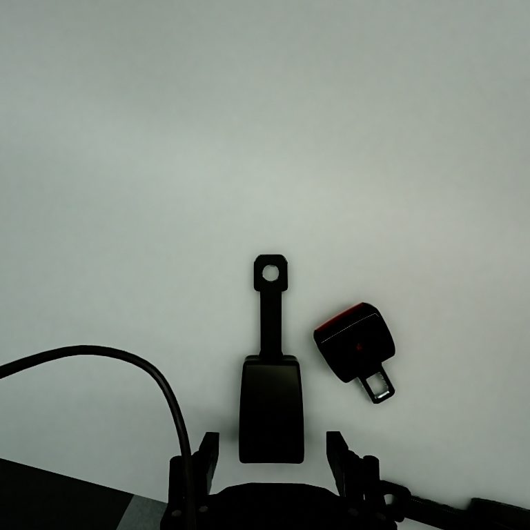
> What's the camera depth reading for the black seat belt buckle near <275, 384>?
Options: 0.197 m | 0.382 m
0.197 m
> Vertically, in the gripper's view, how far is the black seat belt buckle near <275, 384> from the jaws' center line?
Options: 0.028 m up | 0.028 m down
0.028 m up
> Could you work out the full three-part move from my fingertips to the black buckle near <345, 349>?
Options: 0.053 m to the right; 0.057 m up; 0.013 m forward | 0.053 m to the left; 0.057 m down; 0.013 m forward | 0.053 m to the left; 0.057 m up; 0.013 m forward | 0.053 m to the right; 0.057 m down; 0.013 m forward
0.053 m to the right; 0.057 m up; 0.013 m forward
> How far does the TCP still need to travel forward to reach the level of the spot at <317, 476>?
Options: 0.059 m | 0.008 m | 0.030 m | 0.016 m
0.059 m
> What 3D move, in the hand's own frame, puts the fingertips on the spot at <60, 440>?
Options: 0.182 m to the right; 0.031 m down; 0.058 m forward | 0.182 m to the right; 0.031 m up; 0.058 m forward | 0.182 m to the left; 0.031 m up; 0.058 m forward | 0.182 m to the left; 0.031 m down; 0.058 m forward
0.182 m to the left; 0.031 m down; 0.058 m forward
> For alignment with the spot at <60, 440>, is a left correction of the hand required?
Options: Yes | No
Yes
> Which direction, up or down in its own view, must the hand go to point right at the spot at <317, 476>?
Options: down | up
down
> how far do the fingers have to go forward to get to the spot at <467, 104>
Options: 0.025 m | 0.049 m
0.025 m
